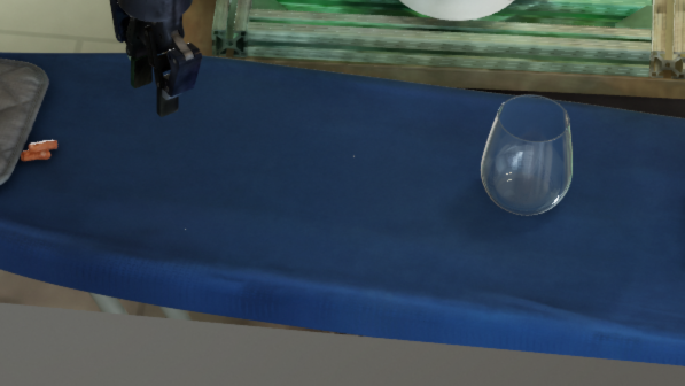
The true width of the glass cup located at (508, 164) is 0.1 m.
